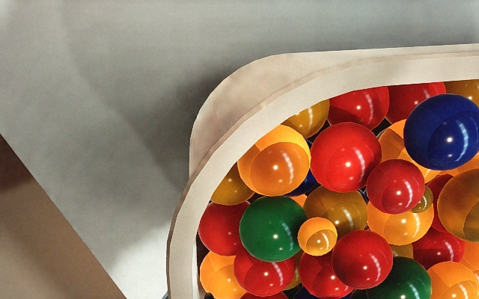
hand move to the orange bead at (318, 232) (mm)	right by 31, then up by 18, then forward by 8
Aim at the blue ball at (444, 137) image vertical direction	up
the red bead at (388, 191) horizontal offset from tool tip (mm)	right by 46
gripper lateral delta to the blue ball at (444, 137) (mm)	right by 55
